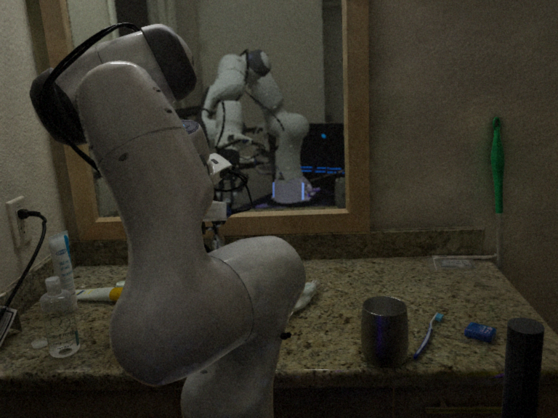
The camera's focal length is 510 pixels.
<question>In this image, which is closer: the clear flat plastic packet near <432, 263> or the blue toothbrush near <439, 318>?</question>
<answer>blue toothbrush</answer>
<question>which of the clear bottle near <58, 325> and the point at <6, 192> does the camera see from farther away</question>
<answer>point at <6, 192></answer>
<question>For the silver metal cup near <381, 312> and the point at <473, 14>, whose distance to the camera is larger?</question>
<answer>point at <473, 14></answer>
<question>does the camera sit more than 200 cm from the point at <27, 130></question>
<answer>No.</answer>
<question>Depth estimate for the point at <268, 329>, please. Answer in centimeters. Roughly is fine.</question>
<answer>58</answer>
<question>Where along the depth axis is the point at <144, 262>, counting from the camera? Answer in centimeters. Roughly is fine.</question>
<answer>52</answer>
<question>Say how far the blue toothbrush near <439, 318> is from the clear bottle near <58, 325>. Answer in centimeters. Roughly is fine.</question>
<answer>77</answer>
